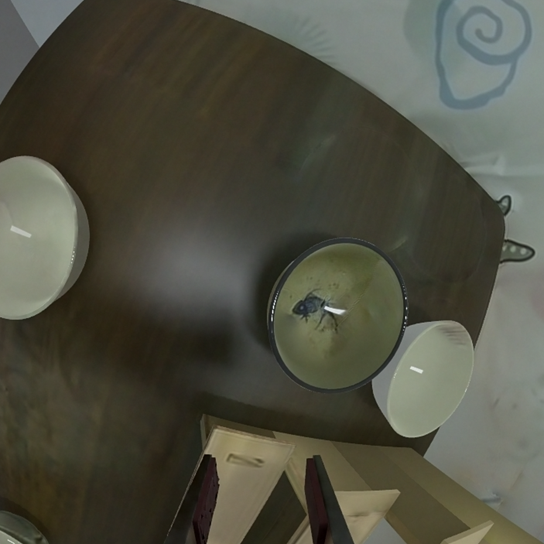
Need depth of the spot at 330,258 from the camera. Give it in millimetres. Reply in plain English.
Answer: The depth of the spot at 330,258 is 231 millimetres.
The spot at 461,538 or the olive green bowl seen at 312,316: which one is farther away from the camera? Reply in plain English.
Answer: Of the pair the spot at 461,538 and the olive green bowl seen at 312,316, the one farther out is the olive green bowl seen at 312,316.
I need to know if the spot at 398,376 is closer than 600 millimetres to the camera. (yes/no)
Answer: Yes.
How much distance separates the camera from the white bowl seen at 11,246 (millimetres)? Reply in plain English.
Answer: The depth at the white bowl seen at 11,246 is 169 millimetres.
Need depth of the spot at 371,525 from the camera. Give it in millimetres. Reply in plain English.
Answer: From the viewpoint of this photo, the spot at 371,525 is 154 millimetres away.
